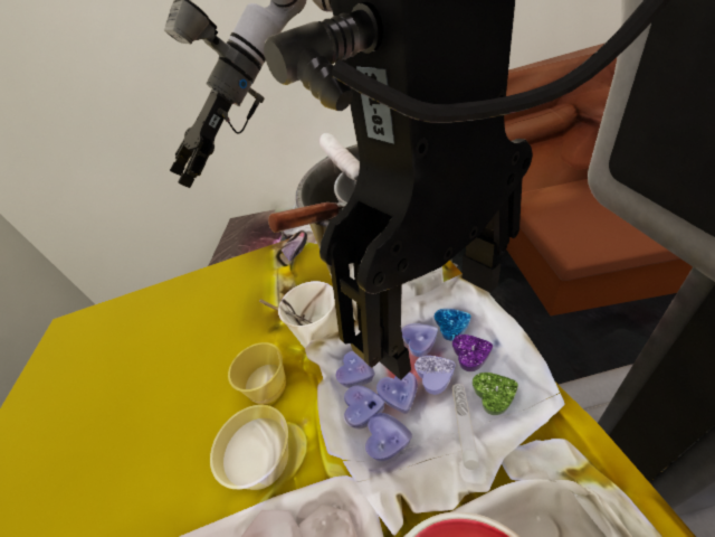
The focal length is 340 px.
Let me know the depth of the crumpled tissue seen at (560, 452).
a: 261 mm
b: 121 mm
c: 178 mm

a

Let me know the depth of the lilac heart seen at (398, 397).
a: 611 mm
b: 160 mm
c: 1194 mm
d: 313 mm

d

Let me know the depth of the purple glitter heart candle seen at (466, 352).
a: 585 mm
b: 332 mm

b

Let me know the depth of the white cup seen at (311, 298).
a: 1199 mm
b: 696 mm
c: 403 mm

c

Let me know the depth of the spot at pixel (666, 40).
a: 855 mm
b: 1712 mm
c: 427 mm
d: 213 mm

d

